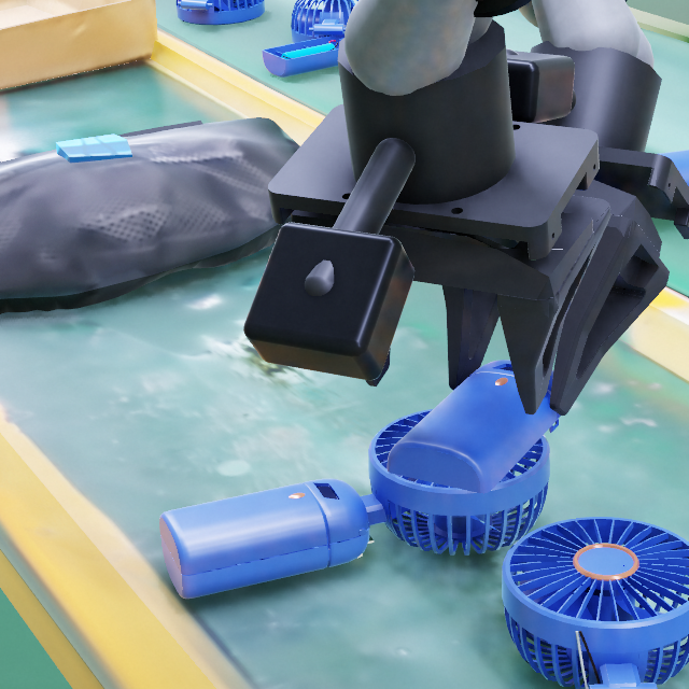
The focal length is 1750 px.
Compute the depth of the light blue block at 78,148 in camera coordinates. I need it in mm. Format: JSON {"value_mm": 1179}
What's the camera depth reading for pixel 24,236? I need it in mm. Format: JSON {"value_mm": 1113}
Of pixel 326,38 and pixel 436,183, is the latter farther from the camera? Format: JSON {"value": false}
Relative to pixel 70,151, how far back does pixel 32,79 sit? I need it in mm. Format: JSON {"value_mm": 402}
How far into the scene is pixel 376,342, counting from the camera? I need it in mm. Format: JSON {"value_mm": 533}
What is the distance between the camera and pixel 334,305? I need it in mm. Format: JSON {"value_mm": 534}
